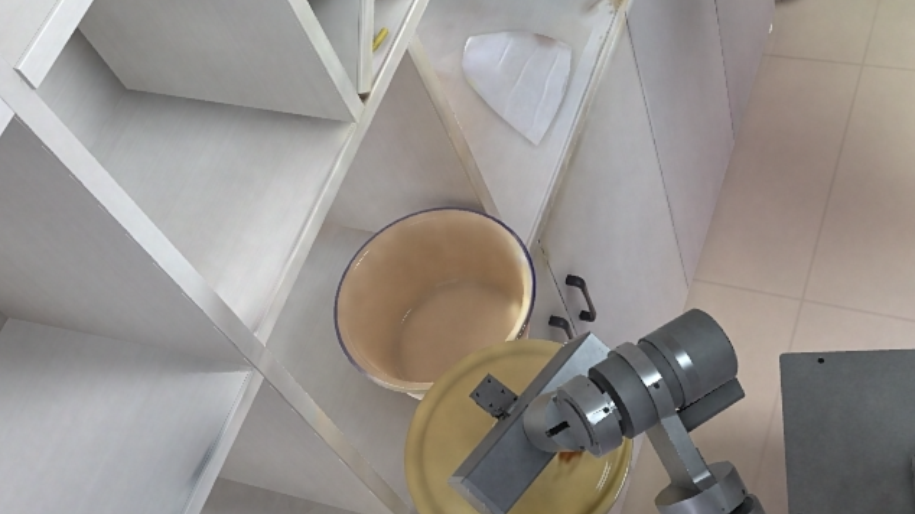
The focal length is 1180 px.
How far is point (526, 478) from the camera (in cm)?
94.5
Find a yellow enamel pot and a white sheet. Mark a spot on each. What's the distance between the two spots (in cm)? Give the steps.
Yellow enamel pot: pixel (469, 267), depth: about 143.5 cm
White sheet: pixel (536, 80), depth: about 159.5 cm
Offset in the image plane: about 26.4 cm
Depth offset = 159.5 - 143.5 = 16.0 cm
Straight-line distance = sqrt(offset in the image plane^2 + depth offset^2) = sqrt(26.4^2 + 16.0^2) = 30.9 cm
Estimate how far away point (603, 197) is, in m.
1.708
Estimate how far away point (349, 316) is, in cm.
134.6
